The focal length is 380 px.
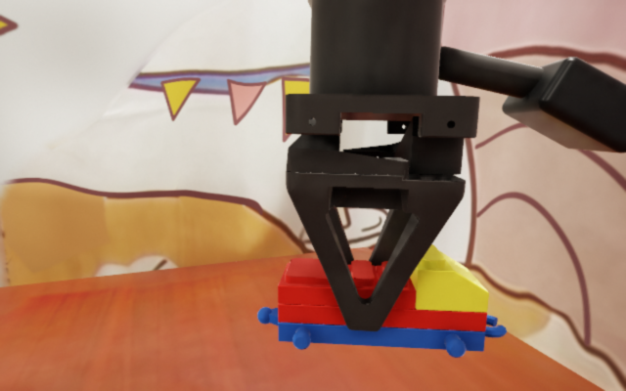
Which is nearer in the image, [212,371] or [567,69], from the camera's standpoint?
[567,69]

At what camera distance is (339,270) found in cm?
16.1

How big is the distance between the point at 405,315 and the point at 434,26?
4.85 inches

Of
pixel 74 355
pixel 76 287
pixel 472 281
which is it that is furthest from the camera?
pixel 76 287

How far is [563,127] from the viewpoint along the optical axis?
156mm

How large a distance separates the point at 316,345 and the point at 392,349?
0.223ft

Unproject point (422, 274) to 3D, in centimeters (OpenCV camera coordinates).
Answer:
(4.9, 3.5, 16.8)

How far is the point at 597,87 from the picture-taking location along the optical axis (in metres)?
0.144

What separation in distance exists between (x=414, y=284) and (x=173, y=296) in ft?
1.125

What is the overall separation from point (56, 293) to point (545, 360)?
0.514 metres

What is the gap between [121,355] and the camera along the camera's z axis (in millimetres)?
323

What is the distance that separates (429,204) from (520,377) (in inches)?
9.56

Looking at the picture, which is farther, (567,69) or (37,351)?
(37,351)

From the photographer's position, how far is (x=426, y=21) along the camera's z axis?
144 millimetres

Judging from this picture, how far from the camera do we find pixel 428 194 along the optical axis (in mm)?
139

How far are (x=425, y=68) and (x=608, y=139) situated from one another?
77 millimetres

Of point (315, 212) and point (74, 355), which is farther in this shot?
point (74, 355)

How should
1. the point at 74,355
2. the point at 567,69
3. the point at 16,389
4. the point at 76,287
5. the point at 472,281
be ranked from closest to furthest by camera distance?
1. the point at 567,69
2. the point at 472,281
3. the point at 16,389
4. the point at 74,355
5. the point at 76,287

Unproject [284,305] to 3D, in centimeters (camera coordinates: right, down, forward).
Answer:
(-1.3, 5.1, 17.6)

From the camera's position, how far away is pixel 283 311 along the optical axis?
0.579ft

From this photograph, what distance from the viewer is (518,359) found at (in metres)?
0.322

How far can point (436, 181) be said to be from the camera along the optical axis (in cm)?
13.7

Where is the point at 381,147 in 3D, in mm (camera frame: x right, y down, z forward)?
(39, -27, 213)
